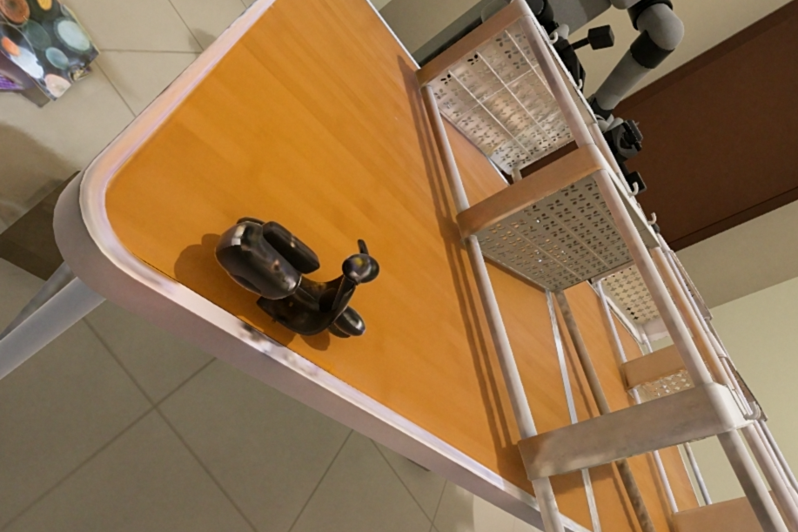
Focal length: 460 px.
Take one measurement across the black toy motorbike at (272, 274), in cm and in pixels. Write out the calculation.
Real size ≈ 7.4 cm
Opposite edges: (218, 263), (353, 291)
Size in pixels = sqrt((353 - 218)^2 + (291 - 263)^2) = 138 px
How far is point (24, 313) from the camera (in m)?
0.425
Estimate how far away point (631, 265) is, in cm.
109.9
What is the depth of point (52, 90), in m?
0.983
